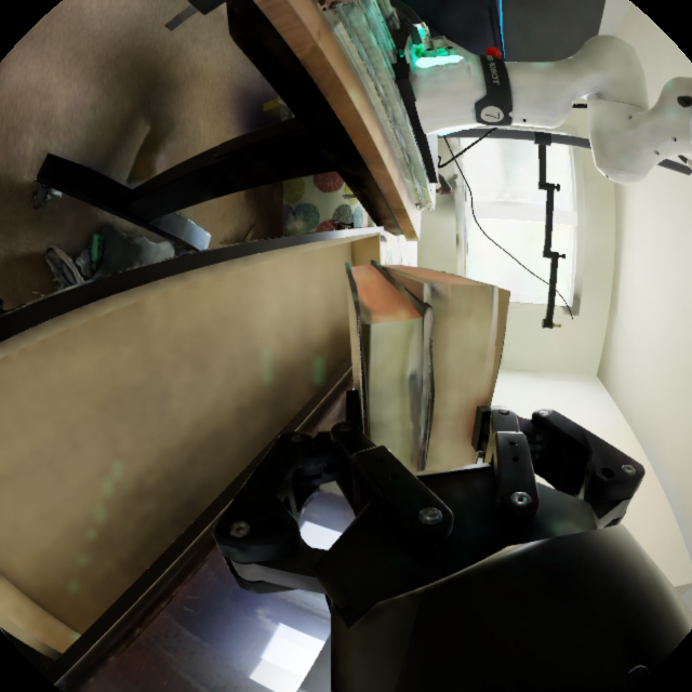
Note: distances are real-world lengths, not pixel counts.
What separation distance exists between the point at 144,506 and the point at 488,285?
1.118ft

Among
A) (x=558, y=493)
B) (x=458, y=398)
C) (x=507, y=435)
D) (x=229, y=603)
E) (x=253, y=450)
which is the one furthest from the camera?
(x=253, y=450)

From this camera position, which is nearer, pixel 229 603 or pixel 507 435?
pixel 507 435

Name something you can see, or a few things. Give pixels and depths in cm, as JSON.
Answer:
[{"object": "book", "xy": [398, 321], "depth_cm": 11.3}]

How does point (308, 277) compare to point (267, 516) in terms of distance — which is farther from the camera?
point (308, 277)

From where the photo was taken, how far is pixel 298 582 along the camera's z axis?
0.064 m

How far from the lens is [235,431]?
36.6 centimetres

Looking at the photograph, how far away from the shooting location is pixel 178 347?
27.9 cm

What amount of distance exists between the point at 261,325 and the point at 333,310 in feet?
0.736

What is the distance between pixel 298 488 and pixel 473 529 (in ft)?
0.239

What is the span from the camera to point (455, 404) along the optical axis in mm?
131

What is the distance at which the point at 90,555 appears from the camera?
165 mm

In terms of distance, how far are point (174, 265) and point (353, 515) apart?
45.2cm

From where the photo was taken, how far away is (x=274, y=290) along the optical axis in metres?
0.420

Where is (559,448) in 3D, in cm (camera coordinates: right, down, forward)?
(9.1, 4.4, 10.5)

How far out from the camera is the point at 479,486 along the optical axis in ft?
0.266

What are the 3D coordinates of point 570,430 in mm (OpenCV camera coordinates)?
(89, 33, 96)

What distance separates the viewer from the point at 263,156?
1.411 feet
